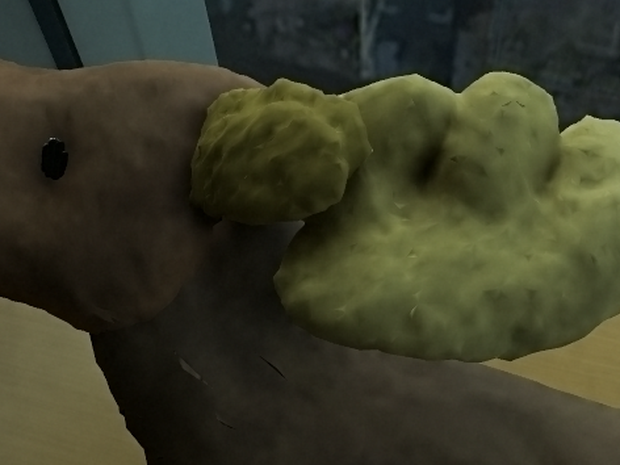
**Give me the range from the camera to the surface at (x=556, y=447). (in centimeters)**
I'd say 11.7 centimeters.

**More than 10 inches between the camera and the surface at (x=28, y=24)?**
Yes

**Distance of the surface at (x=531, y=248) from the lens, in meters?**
It's roughly 0.105 meters from the lens.

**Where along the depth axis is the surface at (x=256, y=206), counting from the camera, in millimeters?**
111 millimeters, roughly.

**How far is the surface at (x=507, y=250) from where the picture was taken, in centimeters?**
About 10.5 centimeters from the camera.

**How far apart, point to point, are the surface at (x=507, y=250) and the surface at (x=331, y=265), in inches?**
I get 0.9 inches.

